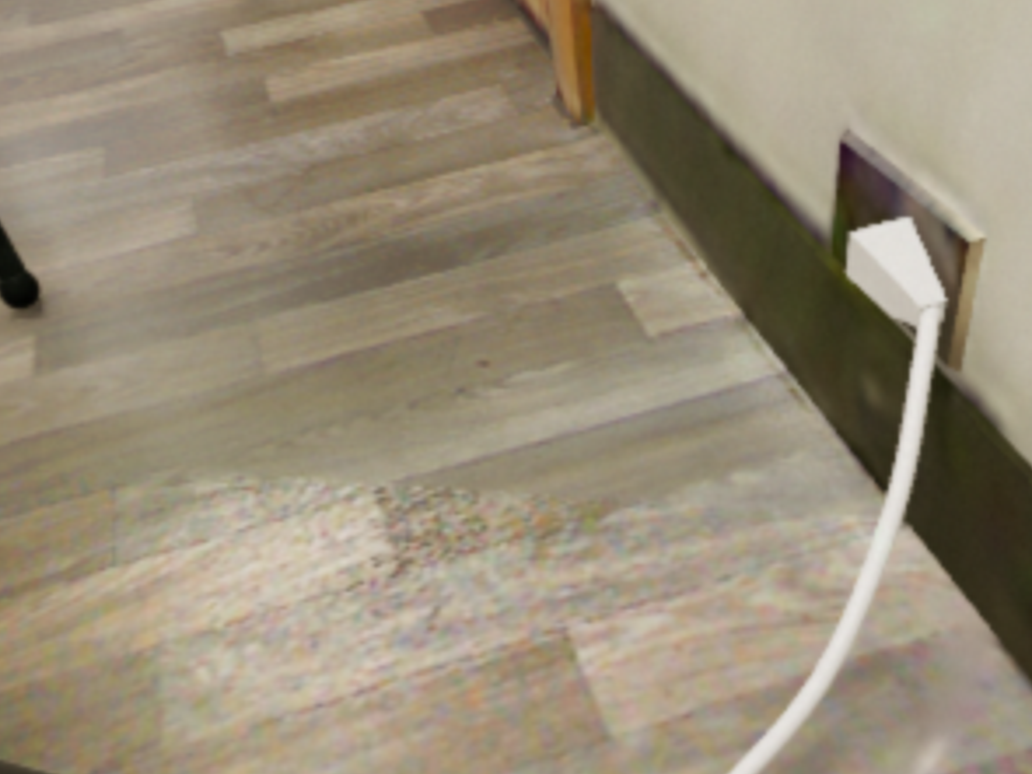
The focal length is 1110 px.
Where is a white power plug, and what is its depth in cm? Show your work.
Position in the image: (890, 267)
Endpoints: (862, 290), (929, 260)
Apparent size = sqrt((929 - 862)**2 + (290 - 260)**2) = 73 px
Real size ~ 3.2 cm
Depth = focal length * real size / apparent size = 1110 * 3.2 / 73 = 48.7 cm
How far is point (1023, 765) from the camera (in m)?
0.47
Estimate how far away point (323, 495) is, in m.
0.64
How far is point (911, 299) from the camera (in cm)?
45.7
